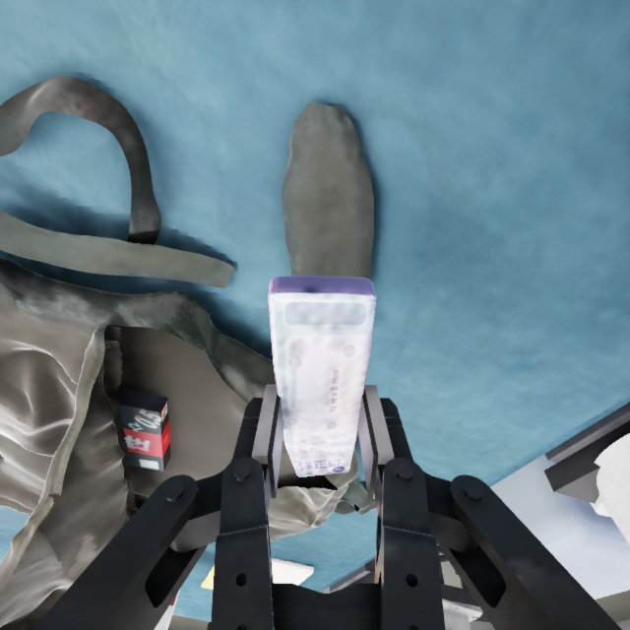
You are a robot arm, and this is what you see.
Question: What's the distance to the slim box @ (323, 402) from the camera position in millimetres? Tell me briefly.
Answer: 135 millimeters or so.

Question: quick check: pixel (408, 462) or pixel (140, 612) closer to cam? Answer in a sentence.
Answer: Pixel (140, 612) is nearer.

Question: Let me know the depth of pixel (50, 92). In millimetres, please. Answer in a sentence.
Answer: That's 138 millimeters.

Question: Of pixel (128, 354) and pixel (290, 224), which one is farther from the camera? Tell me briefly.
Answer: pixel (128, 354)

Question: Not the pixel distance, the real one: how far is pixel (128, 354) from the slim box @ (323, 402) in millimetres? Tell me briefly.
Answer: Roughly 180 millimeters.

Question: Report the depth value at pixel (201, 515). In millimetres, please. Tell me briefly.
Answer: 97 millimeters or so.

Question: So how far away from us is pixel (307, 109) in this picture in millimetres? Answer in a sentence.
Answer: The camera is 147 millimeters from pixel (307, 109).

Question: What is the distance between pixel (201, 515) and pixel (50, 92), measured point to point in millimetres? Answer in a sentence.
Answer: It's about 169 millimeters.

